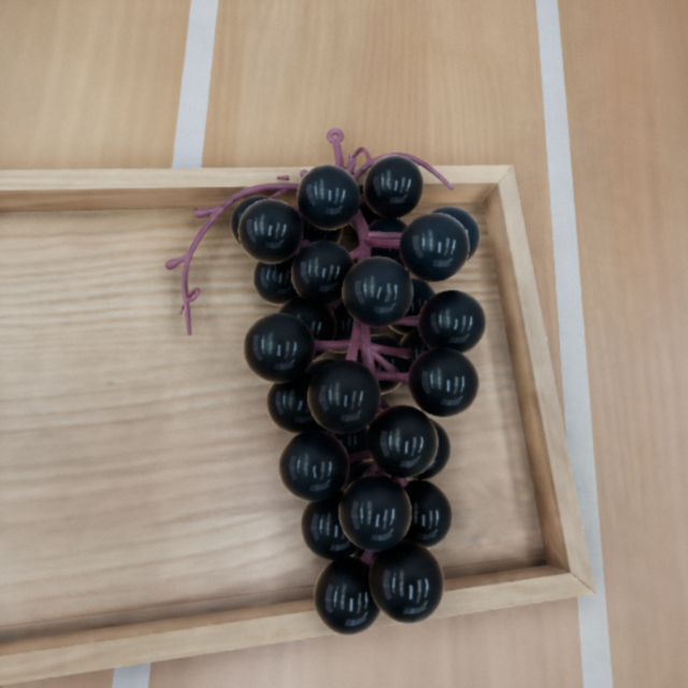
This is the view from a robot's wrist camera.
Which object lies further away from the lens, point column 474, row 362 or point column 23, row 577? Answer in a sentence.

Of point column 474, row 362 and point column 23, row 577, the more remote from the camera is point column 474, row 362.

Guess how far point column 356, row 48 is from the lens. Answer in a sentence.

The distance between the camera and point column 356, row 48 comes out to 9.6 in.

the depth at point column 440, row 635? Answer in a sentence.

Point column 440, row 635 sits 7.5 in from the camera.

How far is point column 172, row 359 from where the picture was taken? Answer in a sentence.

The depth of point column 172, row 359 is 7.5 in.

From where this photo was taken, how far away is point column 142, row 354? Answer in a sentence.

From where the picture was taken, point column 142, row 354 is about 7.4 in away.

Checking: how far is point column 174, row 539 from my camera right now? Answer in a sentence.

The distance from the camera to point column 174, row 539 is 6.9 in.

